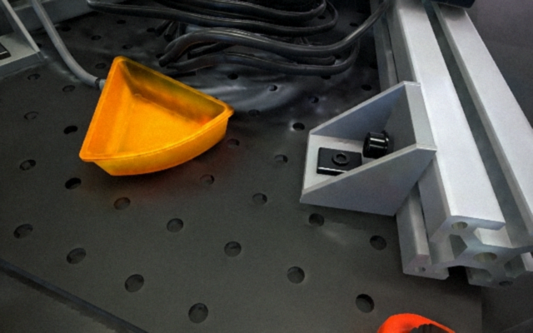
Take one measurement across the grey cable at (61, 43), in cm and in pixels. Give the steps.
Real span ≈ 6.1 cm
Opposite edges: (31, 5), (95, 87)
Span in the image = sqrt((95 - 31)^2 + (87 - 5)^2) = 104 px
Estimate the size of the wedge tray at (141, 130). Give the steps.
Real span ≈ 5.0 cm
Opposite edges: (96, 106), (201, 153)
Span in the image = sqrt((201 - 96)^2 + (153 - 106)^2) = 115 px
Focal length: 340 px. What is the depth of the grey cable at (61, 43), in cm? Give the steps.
Distance from the camera = focal length * real span / span in the image = 340 * 6.1 / 104 = 19.9 cm
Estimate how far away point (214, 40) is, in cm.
15.2
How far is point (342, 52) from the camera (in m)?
0.233
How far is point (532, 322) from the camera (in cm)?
9.8
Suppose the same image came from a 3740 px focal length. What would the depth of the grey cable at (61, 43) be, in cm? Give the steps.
Distance from the camera = focal length * real span / span in the image = 3740 * 6.1 / 104 = 219.4 cm
